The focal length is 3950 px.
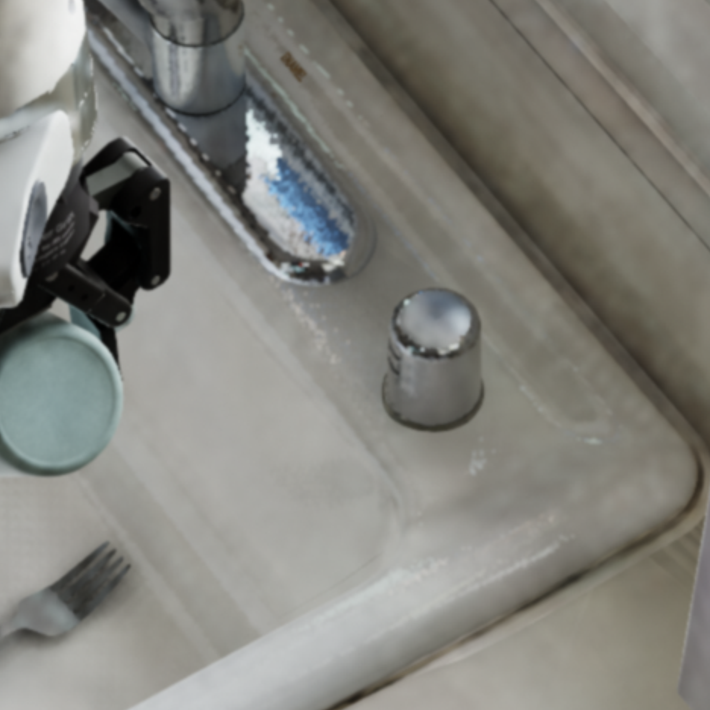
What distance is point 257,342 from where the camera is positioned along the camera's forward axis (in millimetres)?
1829

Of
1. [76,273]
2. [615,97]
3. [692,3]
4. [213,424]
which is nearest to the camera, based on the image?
[76,273]

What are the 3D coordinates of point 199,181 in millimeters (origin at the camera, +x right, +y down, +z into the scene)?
(-73, -81, 1855)

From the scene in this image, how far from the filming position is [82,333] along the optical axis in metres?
1.462

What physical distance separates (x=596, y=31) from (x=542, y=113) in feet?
0.174

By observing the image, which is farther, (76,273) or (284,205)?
(284,205)

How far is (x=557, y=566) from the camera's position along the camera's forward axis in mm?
1731

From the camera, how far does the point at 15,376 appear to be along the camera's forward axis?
4.760ft

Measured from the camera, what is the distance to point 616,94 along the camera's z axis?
178.2 cm

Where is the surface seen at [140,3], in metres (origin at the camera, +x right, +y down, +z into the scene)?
(-0.100, -0.164, 1.852)

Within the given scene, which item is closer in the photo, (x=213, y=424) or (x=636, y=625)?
(x=636, y=625)

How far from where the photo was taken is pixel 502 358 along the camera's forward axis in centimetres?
180.0

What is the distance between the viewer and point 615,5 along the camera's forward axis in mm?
1713

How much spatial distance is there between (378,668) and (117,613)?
27.2 cm

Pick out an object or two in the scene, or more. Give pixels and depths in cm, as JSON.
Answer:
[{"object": "chrome air gap cap", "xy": [446, 349], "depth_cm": 173.4}, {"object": "small fork", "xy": [50, 612], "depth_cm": 193.9}]

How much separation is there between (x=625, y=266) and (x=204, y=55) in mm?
219

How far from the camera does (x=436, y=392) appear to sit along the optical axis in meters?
1.753

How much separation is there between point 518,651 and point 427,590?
0.157ft
